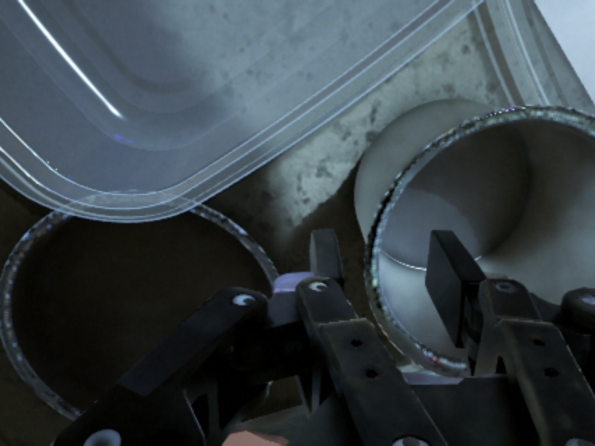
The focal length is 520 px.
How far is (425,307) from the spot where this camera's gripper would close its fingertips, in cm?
6.9

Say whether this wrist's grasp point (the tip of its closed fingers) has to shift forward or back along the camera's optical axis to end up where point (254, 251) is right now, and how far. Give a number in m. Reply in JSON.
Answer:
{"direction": "forward", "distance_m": 0.055}

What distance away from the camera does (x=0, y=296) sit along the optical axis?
0.231 m

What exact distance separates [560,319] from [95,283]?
21.4cm

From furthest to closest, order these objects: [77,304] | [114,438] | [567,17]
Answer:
[77,304], [567,17], [114,438]

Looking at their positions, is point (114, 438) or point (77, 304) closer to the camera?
point (114, 438)

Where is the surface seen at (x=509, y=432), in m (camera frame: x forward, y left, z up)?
(0.087, -0.036, -0.035)

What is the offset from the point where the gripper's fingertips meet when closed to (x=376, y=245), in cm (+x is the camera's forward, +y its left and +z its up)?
(0.1, 0.0, 0.3)

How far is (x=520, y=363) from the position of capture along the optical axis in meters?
0.094

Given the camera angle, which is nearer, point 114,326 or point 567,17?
point 567,17

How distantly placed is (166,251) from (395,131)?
124 millimetres

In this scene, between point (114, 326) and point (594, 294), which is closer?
point (594, 294)

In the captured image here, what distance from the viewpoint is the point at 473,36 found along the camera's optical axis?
228mm

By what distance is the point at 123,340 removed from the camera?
27.3 cm

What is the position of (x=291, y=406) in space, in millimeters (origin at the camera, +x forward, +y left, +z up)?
(296, 3, -105)

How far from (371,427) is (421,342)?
12.4 cm

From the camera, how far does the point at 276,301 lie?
0.131m

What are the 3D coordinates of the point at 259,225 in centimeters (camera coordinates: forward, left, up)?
(25.5, 1.9, -0.1)

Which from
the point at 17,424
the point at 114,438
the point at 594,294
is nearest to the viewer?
the point at 114,438

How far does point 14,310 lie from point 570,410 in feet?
0.775

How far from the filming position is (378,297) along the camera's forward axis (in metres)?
0.182

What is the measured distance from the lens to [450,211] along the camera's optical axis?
256 millimetres

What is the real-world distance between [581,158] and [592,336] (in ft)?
0.332

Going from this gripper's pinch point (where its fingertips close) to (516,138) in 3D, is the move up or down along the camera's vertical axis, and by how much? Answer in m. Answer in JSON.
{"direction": "up", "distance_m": 0.051}

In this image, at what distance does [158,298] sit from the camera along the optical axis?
26.6cm

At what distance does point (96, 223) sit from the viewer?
0.249m

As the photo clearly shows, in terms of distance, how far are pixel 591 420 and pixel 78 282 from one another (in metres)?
0.238
